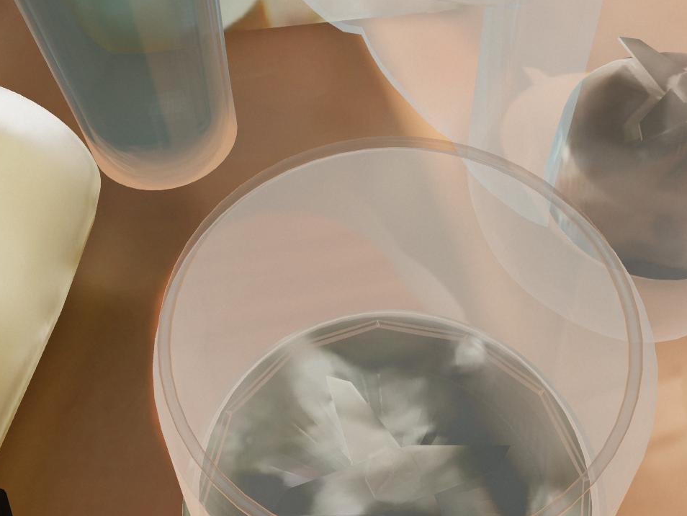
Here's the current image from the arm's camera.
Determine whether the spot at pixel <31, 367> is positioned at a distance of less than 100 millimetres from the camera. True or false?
False.
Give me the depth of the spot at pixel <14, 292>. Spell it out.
One hundred ninety-five millimetres.
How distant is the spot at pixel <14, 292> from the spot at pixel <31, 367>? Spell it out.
Twenty-two millimetres.
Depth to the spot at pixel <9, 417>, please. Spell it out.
Two hundred millimetres.
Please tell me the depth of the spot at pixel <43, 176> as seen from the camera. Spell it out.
Two hundred nine millimetres.
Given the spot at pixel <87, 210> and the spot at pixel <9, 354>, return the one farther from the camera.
The spot at pixel <87, 210>.
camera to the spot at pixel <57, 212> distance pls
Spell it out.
Two hundred eleven millimetres.
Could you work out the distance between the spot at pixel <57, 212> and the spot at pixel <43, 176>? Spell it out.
Ten millimetres.
